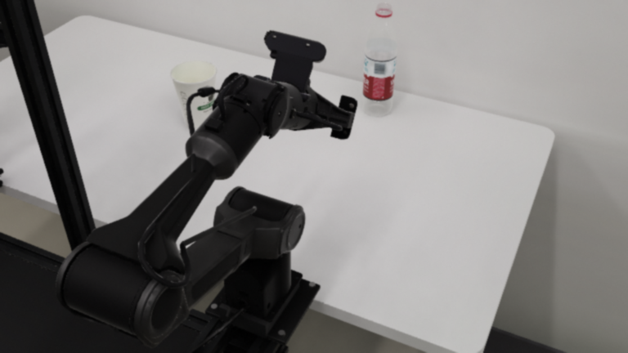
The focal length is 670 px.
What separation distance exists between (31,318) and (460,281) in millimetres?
623

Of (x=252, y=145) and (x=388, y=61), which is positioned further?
(x=388, y=61)

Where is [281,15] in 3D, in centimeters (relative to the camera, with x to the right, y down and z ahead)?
(-7.1, -35.4, 147.9)

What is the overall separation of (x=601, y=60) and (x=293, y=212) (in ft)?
2.40

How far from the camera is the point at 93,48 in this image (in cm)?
157.0

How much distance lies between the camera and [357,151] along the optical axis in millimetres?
1262

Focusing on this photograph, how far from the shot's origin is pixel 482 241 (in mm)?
1076

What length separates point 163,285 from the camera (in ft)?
1.84

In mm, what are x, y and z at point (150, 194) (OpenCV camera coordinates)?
(-151, 17, 622)

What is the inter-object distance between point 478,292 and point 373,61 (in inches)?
19.65

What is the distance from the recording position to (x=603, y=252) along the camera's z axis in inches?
57.80

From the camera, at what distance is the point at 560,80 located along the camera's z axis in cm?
128.5

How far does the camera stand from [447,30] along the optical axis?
1327 millimetres

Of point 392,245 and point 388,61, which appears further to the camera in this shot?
point 388,61

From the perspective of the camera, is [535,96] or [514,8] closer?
[514,8]

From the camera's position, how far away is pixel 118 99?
4.591 feet

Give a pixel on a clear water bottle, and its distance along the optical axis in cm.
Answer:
(373,90), 131.2 cm

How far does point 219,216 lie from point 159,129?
0.56 meters
